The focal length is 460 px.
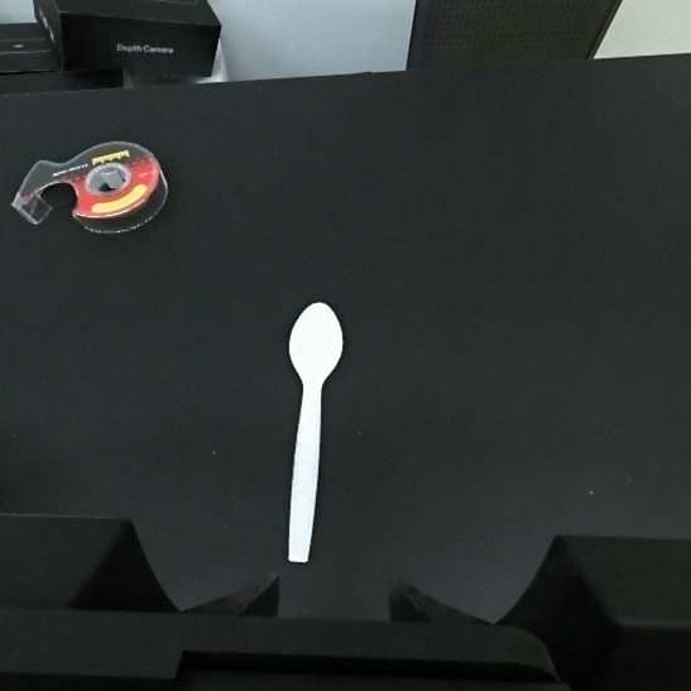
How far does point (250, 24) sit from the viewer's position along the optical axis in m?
0.725

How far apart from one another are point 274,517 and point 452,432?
0.104 m

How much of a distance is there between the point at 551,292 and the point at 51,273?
1.034ft

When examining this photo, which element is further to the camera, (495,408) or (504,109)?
(504,109)

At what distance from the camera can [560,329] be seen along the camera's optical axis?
0.281m

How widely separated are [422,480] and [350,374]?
0.230 feet

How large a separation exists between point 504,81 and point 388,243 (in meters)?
0.189

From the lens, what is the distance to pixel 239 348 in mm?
270

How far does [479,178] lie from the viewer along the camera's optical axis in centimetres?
33.3

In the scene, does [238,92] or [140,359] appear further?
[238,92]

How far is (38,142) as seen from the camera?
0.341 metres

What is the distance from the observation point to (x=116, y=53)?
0.591 m

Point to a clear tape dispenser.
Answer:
(118, 214)

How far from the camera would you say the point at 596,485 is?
9.43 inches

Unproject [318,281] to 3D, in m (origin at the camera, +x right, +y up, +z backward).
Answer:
(-0.017, 0.040, -0.292)

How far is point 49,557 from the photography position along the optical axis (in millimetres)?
42

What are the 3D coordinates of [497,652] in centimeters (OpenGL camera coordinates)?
(1.1, -2.3, -3.4)

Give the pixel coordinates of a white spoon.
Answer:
(306, 349)

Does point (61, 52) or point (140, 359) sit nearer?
point (140, 359)
